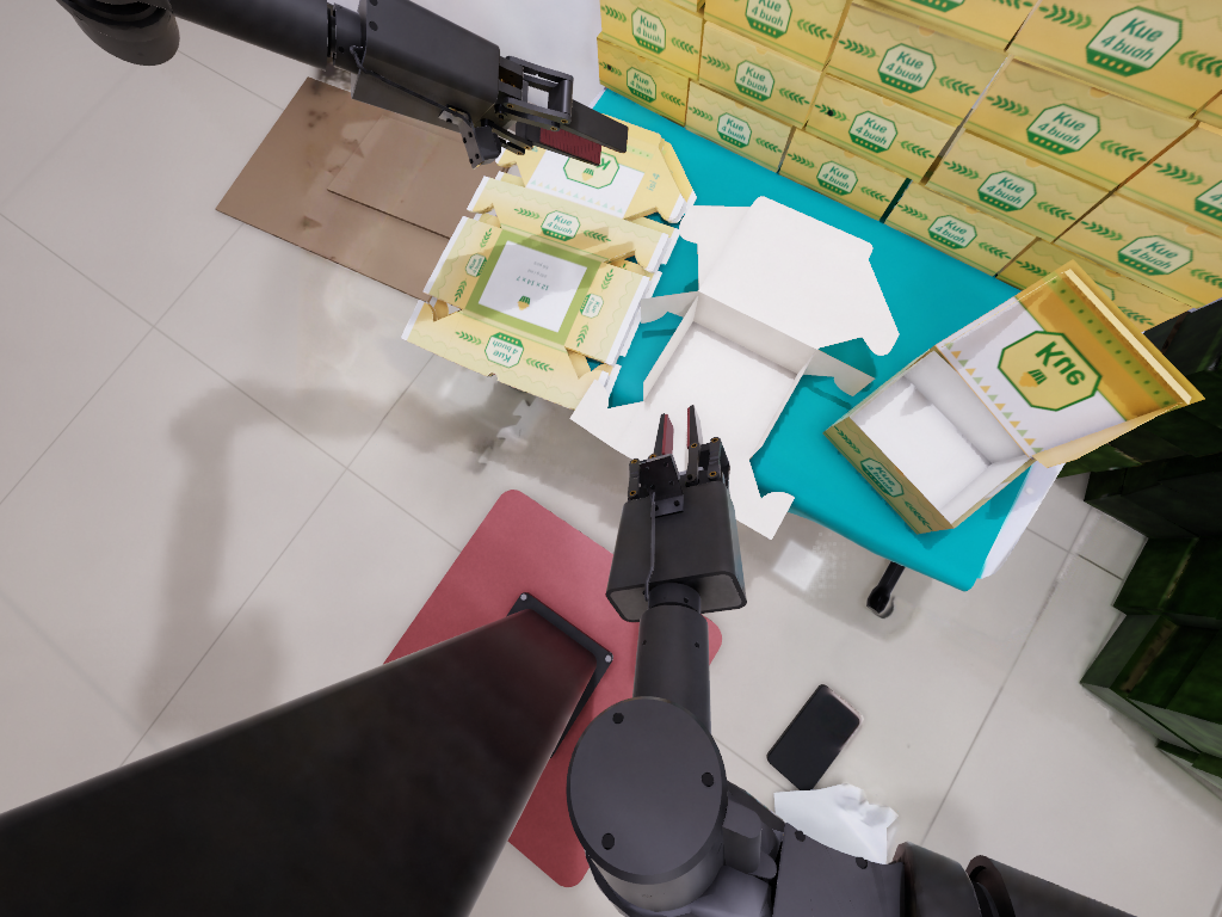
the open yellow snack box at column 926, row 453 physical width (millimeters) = 148
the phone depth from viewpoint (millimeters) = 769
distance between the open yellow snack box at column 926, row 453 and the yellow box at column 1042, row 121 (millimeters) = 315
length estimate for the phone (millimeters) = 158
